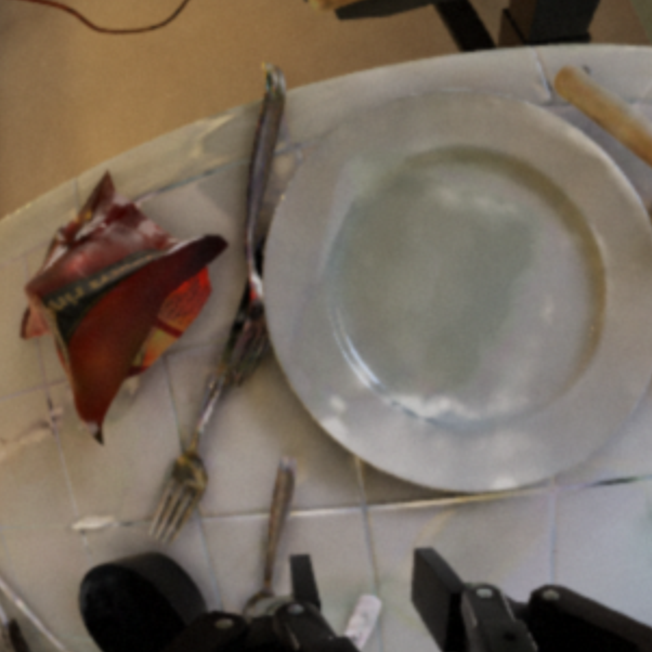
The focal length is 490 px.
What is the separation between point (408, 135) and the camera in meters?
0.249

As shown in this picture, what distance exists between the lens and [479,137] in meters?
0.242

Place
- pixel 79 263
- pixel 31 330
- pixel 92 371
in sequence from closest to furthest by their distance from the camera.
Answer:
pixel 92 371, pixel 79 263, pixel 31 330

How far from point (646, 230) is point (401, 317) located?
0.141 m

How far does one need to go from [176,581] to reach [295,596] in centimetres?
20.2

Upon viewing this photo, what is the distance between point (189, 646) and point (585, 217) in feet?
0.833

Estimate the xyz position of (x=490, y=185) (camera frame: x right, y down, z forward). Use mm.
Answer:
(87, -79, 250)

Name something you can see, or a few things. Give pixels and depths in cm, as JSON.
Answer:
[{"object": "metal fork", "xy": [189, 468], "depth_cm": 29.4}, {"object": "white plate", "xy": [440, 211], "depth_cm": 25.6}, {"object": "red snack bag", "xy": [111, 332], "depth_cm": 24.1}]

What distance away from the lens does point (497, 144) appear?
0.789 feet

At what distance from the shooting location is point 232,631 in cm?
9.5

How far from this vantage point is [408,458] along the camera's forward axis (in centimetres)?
24.6

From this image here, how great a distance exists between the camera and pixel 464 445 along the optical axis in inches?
9.57

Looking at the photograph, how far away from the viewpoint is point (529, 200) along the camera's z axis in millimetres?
245

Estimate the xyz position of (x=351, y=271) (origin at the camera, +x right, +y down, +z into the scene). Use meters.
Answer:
(0.014, -0.029, 0.266)

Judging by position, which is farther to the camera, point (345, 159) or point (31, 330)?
point (31, 330)

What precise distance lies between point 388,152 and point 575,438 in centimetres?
17.4

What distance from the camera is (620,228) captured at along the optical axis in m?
0.223

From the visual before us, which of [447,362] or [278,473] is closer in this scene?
[447,362]
